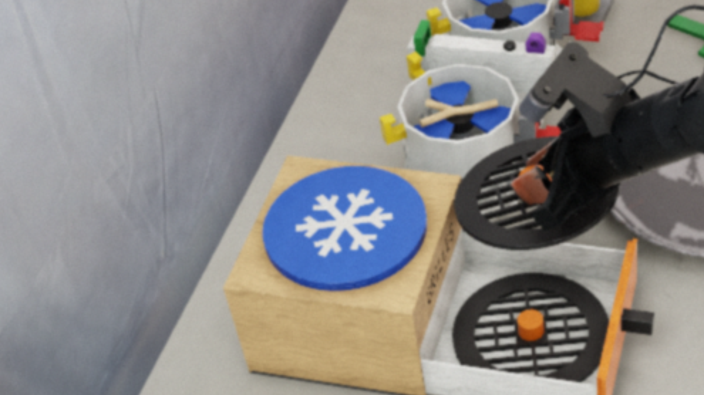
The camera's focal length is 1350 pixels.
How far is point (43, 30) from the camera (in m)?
1.160
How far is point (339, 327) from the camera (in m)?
1.197
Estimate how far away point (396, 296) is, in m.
1.174
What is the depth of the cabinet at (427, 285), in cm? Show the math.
Actual size ~ 37.9 cm
Edge pixels: (236, 260), (654, 315)
Size in the image = sqrt((654 - 236)**2 + (315 - 260)**2) = 422 px
Distance = focal length * actual size / size in the image = 1350 * 37.9 / 422 = 121.2 cm
